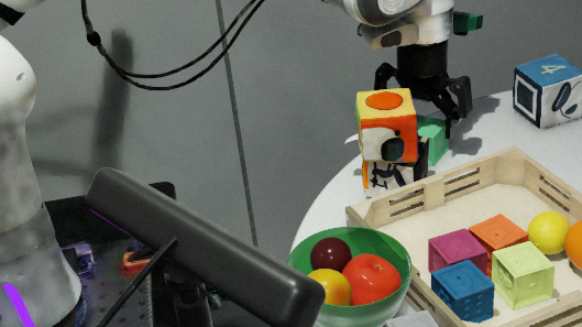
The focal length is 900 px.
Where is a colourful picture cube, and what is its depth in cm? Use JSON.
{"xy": [394, 133], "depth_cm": 125.4}
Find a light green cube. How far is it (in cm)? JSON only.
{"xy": [522, 270], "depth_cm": 110.0}
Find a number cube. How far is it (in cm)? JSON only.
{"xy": [555, 80], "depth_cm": 140.2}
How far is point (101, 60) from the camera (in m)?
2.015
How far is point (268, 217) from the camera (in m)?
2.277
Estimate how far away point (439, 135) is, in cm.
140.1
